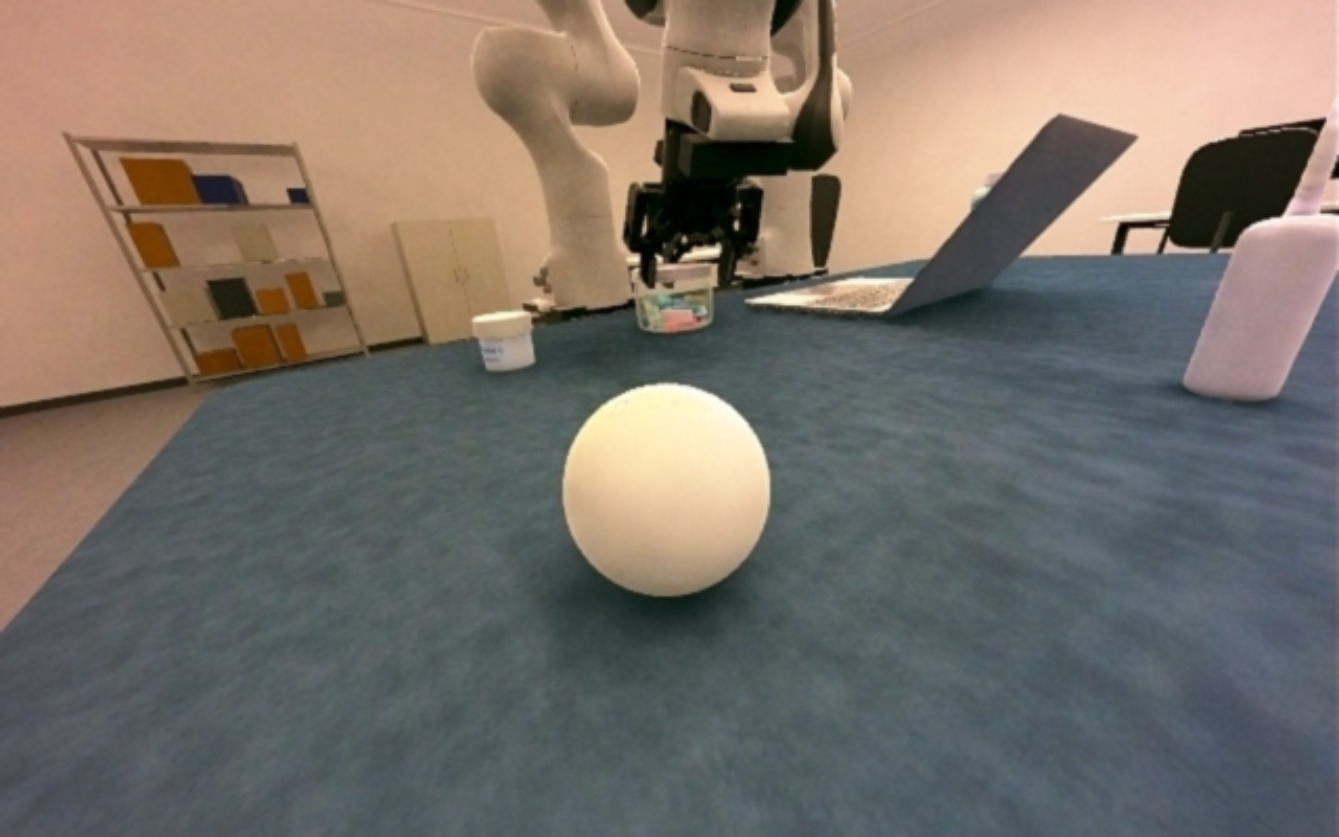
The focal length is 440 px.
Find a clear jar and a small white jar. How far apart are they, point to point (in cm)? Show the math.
Clear jar: at (660, 304), depth: about 52.2 cm
Small white jar: at (513, 352), depth: about 42.1 cm
Offset across the image: about 15.6 cm
Depth offset = 52.2 - 42.1 = 10.1 cm
Distance = sqrt(offset across the image^2 + depth offset^2) = sqrt(15.6^2 + 10.1^2) = 18.6 cm
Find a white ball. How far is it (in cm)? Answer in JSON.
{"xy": [670, 499], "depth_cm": 10.9}
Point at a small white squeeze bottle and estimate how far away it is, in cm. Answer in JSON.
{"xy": [1283, 250], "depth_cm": 21.3}
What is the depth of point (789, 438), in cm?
24.0
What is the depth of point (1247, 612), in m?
0.119
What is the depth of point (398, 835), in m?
0.088
